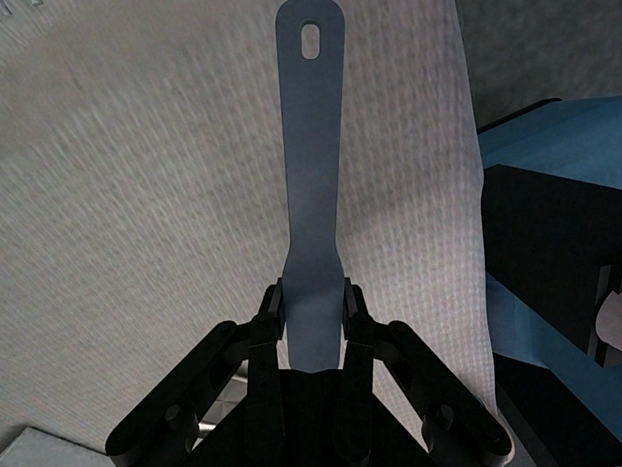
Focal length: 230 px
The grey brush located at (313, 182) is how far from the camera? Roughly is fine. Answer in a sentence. From the viewpoint of this photo, the grey brush located at (313, 182) is 4 inches away.
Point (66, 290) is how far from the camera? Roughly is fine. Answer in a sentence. From the viewpoint of this photo, point (66, 290) is 9 inches away.
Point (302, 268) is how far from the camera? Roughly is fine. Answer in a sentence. From the viewpoint of this photo, point (302, 268) is 5 inches away.
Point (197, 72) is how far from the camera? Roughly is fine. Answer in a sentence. From the viewpoint of this photo, point (197, 72) is 6 inches away.
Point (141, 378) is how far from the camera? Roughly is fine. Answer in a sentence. From the viewpoint of this photo, point (141, 378) is 11 inches away.
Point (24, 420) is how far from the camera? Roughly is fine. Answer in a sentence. From the viewpoint of this photo, point (24, 420) is 13 inches away.
